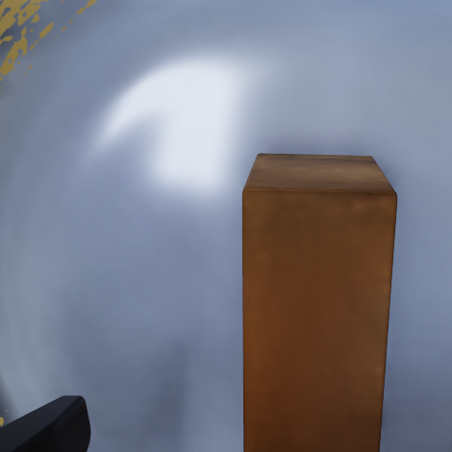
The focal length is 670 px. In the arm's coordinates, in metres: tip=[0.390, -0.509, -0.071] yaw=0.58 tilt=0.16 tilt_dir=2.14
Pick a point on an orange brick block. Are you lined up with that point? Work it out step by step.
Orange brick block: at (335, 409)
Spot straight below the gripper: (307, 351)
Gap right in the picture: about 0.007 m
Gap up in the picture: about -0.015 m
Picture right, in the arm's axes = (cos(yaw), sin(yaw)) = (cos(0.58), sin(0.58)) = (0.836, 0.548)
Picture up, in the arm's axes = (-sin(yaw), cos(yaw)) = (-0.548, 0.836)
Move = gap right * picture right + gap up * picture up = 0.007 * (0.836, 0.548) + (-0.015) * (-0.548, 0.836) = (0.014, -0.009) m
New position = tip + move = (0.390, -0.509) + (0.014, -0.009) = (0.404, -0.518) m
Distance to move = sqrt(0.014^2 + (-0.009)^2) = 0.017 m
Lined up (within 0.02 m)? 0.017 < 0.02, so yes
